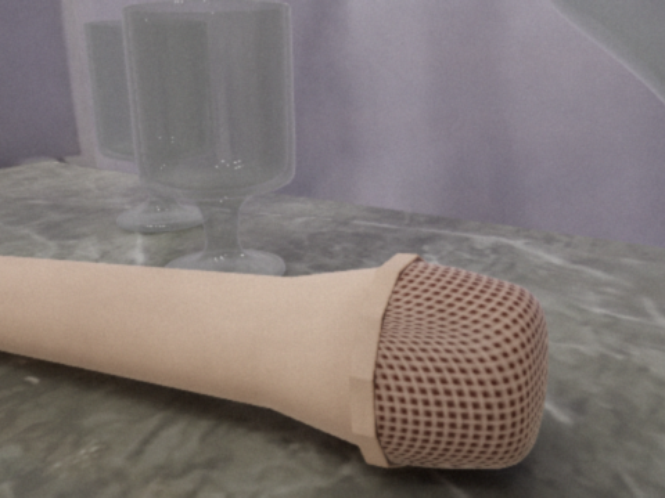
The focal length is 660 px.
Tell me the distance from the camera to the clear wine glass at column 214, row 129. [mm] 245 mm.
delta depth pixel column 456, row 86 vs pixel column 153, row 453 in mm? 286 mm.
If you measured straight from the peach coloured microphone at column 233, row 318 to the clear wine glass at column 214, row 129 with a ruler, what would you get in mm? 108 mm.
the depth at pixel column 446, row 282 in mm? 141 mm.
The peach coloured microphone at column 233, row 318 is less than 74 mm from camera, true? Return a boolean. False
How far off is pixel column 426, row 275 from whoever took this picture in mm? 144 mm.
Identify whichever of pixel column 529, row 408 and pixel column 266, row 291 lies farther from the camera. Pixel column 266, row 291.
